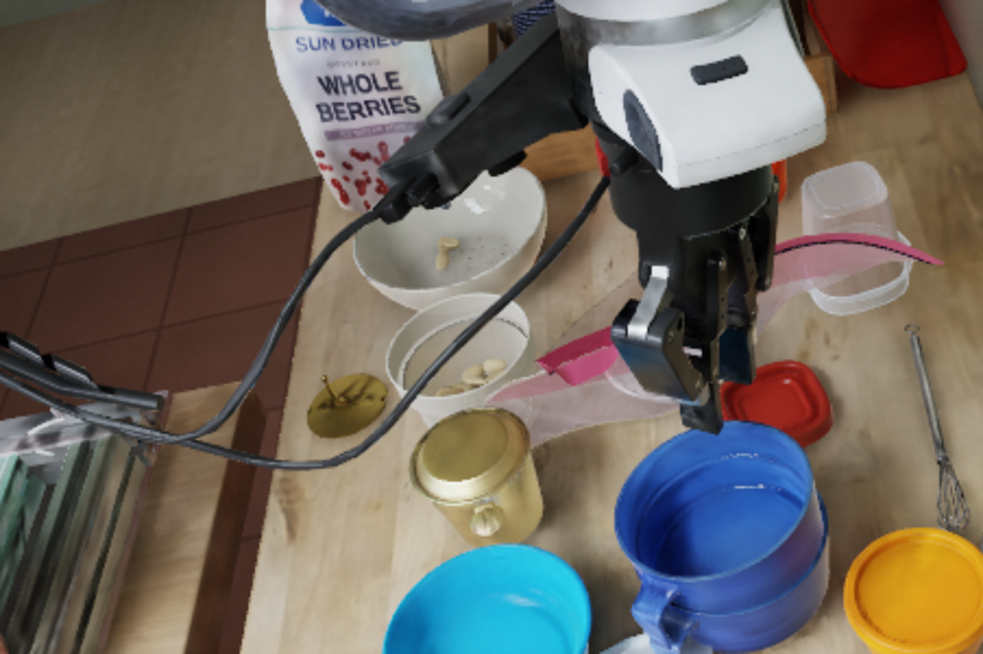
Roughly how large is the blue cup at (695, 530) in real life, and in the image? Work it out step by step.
Physical span ≈ 10.7 cm
Endpoints: (632, 562), (812, 472)
Span in pixels = √((812 - 632)² + (562 - 472)²) = 201 px
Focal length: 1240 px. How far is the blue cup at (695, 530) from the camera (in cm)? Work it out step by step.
Depth = focal length × physical span / span in pixels = 1240 × 10.7 / 201 = 66.0 cm
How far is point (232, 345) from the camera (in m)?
2.389
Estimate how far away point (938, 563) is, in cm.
64.6
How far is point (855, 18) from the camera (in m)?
0.976
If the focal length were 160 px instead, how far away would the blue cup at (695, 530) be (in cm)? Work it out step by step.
Depth = focal length × physical span / span in pixels = 160 × 10.7 / 201 = 8.5 cm
